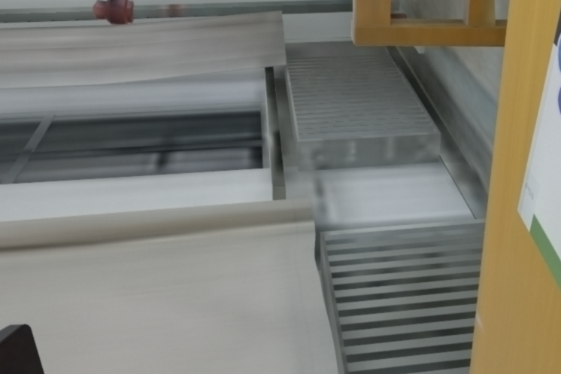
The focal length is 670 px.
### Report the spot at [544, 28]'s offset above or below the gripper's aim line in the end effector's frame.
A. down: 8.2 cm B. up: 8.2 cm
A

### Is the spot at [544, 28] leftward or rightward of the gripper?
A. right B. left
A

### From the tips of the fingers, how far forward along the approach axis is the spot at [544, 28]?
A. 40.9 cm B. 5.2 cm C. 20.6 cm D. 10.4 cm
A

